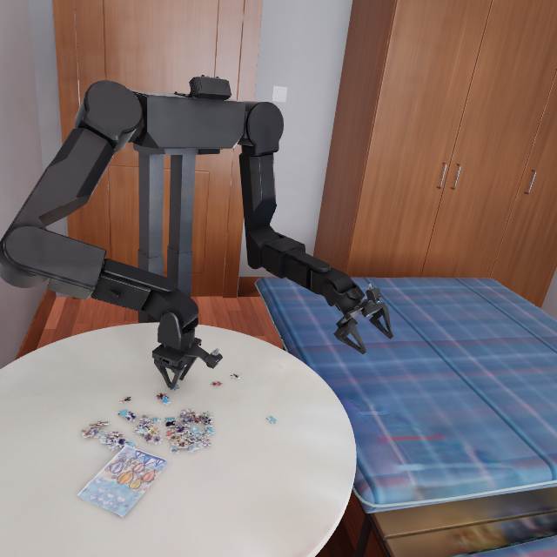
Which is closer to where the photo was taken from, the spot at pixel (510, 448) or the printed puzzle picture card seen at (119, 492)?
the printed puzzle picture card seen at (119, 492)

From the camera, how far is the spot at pixel (244, 355)?
around 1.219 m

is the spot at pixel (16, 171) closer than 1 m to the camera
nope

The spot at pixel (112, 197) is less than 6 m from camera, true?
yep

